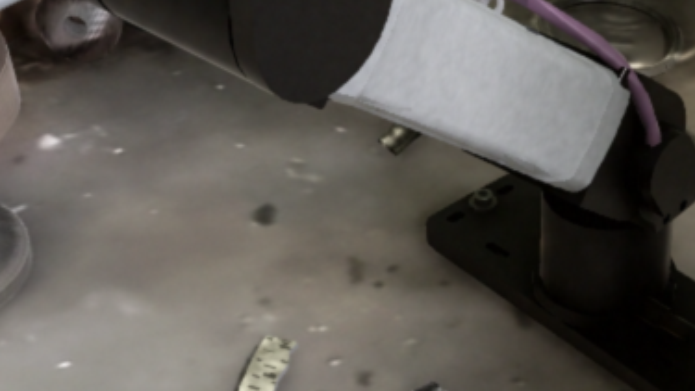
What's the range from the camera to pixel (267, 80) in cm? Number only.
54
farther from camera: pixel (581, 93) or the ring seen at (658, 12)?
ring seen at (658, 12)
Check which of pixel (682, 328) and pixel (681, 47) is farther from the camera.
pixel (681, 47)
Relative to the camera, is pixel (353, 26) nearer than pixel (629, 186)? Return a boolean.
true
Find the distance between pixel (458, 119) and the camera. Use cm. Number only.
66
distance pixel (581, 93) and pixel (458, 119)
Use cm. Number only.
8
